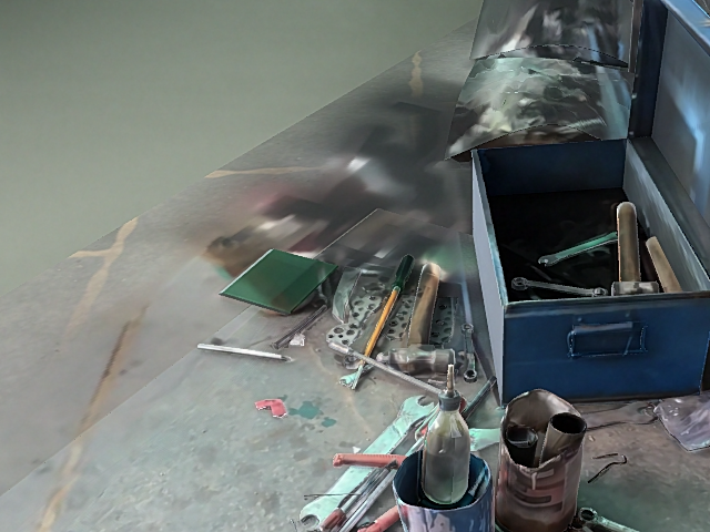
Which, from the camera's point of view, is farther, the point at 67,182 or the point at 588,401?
the point at 67,182

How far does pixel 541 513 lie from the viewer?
0.97 m

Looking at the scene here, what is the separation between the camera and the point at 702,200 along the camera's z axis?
48.10 inches

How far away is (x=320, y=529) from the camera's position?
3.391 ft

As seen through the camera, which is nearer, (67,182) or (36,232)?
(36,232)

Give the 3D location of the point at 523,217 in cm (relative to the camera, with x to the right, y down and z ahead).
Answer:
(28.4, -8.2, 144.5)

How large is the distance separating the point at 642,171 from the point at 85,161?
4.118 feet

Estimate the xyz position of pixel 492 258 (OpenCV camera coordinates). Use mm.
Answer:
(195, -10, 1215)

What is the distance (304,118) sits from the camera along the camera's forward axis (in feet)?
6.86

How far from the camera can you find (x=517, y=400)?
1.00m

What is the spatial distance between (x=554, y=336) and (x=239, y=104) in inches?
52.02

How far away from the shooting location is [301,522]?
104.7 cm

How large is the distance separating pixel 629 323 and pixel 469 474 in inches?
11.78

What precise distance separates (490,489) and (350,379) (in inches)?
14.90

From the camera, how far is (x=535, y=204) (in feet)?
4.85

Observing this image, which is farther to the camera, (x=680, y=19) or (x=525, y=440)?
(x=680, y=19)

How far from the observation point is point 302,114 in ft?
6.92
